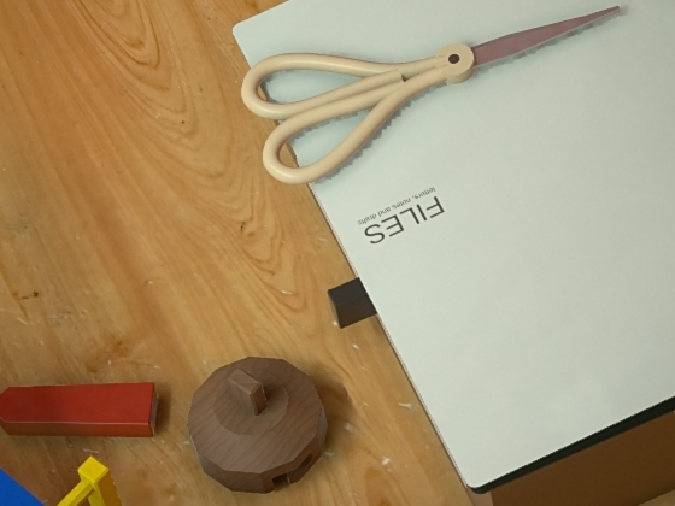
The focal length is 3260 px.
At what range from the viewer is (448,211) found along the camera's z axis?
161.4 cm

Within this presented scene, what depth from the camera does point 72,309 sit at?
1.715m

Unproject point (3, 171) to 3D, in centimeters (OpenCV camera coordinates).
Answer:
(-18.1, -4.4, 177.0)

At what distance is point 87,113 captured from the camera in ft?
5.855

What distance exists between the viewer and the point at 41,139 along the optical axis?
1.779m

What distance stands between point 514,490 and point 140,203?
0.309 meters

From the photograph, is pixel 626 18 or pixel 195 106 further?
pixel 195 106

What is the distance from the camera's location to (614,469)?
1.569 metres

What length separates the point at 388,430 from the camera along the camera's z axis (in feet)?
5.411

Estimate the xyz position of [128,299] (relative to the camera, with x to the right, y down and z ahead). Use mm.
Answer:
(-110, 24, 1714)

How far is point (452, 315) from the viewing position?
1.582 metres

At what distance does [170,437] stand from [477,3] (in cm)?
27.3

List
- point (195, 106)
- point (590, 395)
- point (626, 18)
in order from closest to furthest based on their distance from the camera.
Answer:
point (590, 395), point (626, 18), point (195, 106)

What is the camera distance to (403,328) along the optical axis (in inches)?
62.31

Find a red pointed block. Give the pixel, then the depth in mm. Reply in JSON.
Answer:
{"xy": [66, 404], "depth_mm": 1665}

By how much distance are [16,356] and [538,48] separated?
31.6 centimetres

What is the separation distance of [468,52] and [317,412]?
198 millimetres

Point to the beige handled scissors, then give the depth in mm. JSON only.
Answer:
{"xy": [377, 80], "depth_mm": 1653}
